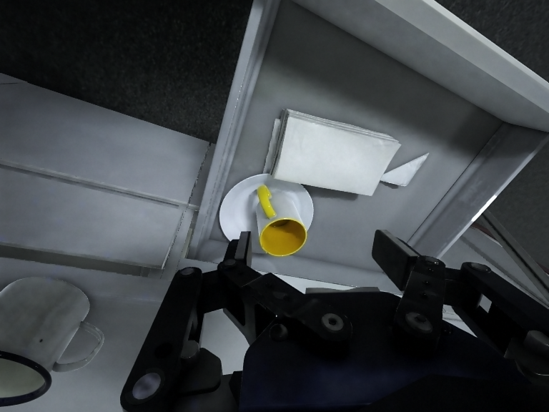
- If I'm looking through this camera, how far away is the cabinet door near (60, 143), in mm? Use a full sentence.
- In camera coordinates, the cabinet door near (60, 143) has a depth of 515mm.
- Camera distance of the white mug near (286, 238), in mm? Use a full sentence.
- Relative to the camera, the white mug near (286, 238) sits at a depth of 439mm.
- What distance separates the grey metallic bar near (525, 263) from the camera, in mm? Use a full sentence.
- The grey metallic bar near (525, 263) is at a depth of 821mm.
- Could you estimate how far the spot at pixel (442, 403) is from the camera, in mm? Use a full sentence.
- From where the picture was taken, the spot at pixel (442, 403) is about 33mm away.
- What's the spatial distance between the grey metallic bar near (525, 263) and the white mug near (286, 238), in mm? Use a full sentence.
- The estimated distance from the white mug near (286, 238) to the grey metallic bar near (525, 263) is 978mm.
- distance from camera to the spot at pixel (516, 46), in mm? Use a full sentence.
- The spot at pixel (516, 46) has a depth from the camera of 1042mm.
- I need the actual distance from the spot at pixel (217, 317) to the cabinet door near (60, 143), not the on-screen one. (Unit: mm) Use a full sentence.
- The spot at pixel (217, 317) and the cabinet door near (60, 143) are 543mm apart.
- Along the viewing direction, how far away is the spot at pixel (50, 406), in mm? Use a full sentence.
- The range from the camera to the spot at pixel (50, 406) is 370mm.
